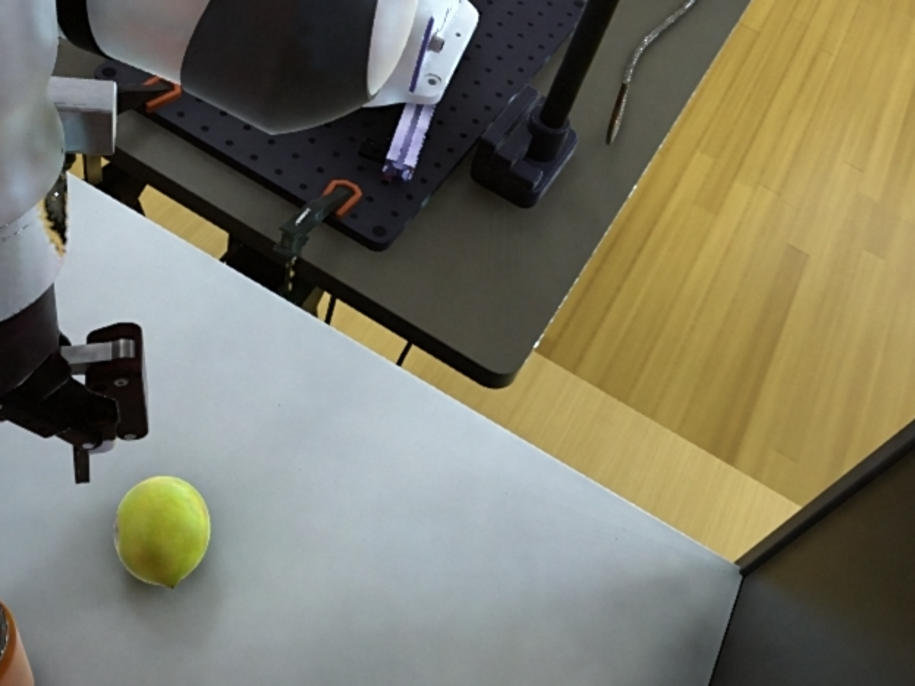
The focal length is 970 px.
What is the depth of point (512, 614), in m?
0.615
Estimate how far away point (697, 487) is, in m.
1.761
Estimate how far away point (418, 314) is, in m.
0.786
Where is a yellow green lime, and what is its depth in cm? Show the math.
Pixel: (153, 534)
Edges: (118, 508), (205, 551)
Size in the image = √((205 − 118)² + (551 − 508)²) = 97 px
Real size ≈ 5.5 cm
Depth = focal length × real size ÷ size in the image = 970 × 5.5 ÷ 97 = 55.0 cm
